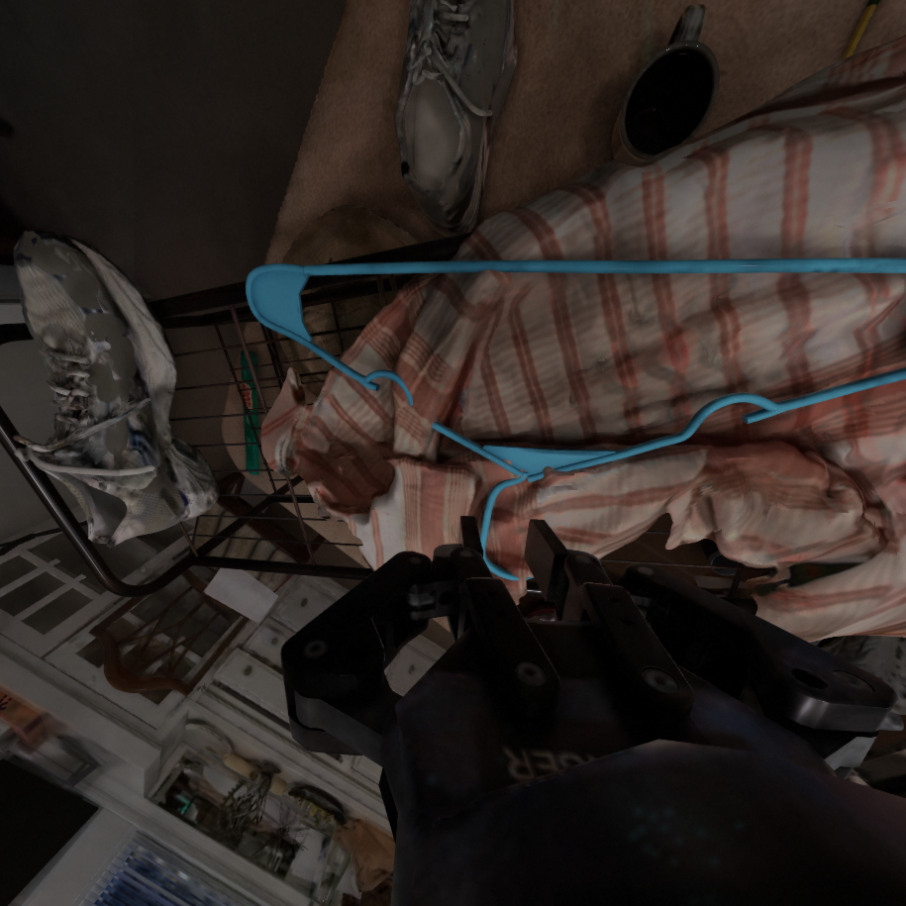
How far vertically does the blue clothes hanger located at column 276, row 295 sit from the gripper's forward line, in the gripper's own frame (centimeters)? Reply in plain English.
Seen from the wrist camera, the blue clothes hanger located at column 276, row 295 sits off the gripper axis vertically, at 12.8 cm up.

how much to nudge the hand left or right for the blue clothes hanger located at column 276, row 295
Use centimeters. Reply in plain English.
Lining my fingers up with the blue clothes hanger located at column 276, row 295 takes a sideways move of 14.5 cm to the left.

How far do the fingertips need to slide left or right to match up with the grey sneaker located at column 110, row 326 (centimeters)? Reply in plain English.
Relative to the jaws, the side-to-side position of the grey sneaker located at column 110, row 326 is 29.0 cm to the left.

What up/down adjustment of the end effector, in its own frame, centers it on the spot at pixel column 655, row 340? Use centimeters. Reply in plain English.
The gripper's vertical error to the spot at pixel column 655, row 340, expressed in its own frame, is 9.6 cm up.

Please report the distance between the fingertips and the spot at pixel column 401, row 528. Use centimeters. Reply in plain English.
Measured at the fingertips, my distance to the spot at pixel column 401, row 528 is 16.0 cm.

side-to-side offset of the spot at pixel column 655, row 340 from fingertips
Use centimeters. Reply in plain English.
Compared with the fingertips, the spot at pixel column 655, row 340 sits off to the side by 10.7 cm to the right.

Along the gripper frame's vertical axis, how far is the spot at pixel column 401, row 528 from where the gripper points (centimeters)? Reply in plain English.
The up/down offset of the spot at pixel column 401, row 528 from the tool axis, in the end effector's frame, is 5.8 cm down.

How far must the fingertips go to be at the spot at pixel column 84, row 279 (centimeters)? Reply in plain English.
The distance from the fingertips to the spot at pixel column 84, row 279 is 35.8 cm.

